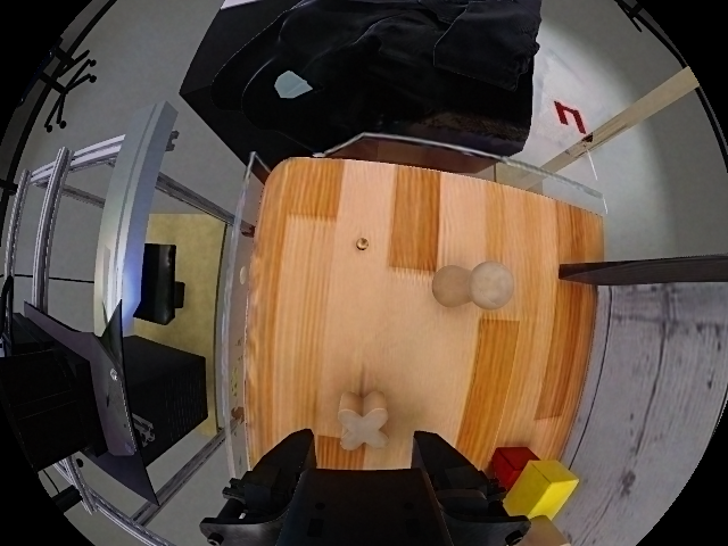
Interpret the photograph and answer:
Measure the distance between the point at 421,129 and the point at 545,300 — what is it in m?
0.27

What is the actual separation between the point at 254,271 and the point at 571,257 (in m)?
0.21

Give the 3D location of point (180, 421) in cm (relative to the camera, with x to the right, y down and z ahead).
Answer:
(-36.5, 29.5, 38.1)

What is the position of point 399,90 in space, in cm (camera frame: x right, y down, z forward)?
(3.7, -18.9, 22.9)

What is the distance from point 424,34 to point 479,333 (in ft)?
0.82

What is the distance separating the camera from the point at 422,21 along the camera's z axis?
0.574 ft

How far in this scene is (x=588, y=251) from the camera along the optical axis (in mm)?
151

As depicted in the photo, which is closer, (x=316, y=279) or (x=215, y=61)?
(x=316, y=279)

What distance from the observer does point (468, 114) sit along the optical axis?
0.900 feet

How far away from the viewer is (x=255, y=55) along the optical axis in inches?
7.22

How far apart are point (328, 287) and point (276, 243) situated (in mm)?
40

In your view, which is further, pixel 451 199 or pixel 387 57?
pixel 387 57

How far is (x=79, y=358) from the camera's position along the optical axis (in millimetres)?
113

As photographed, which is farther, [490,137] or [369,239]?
[490,137]

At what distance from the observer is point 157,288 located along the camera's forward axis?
0.547 ft

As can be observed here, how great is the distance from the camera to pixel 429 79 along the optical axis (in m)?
0.21

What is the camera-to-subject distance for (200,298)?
20.19 inches
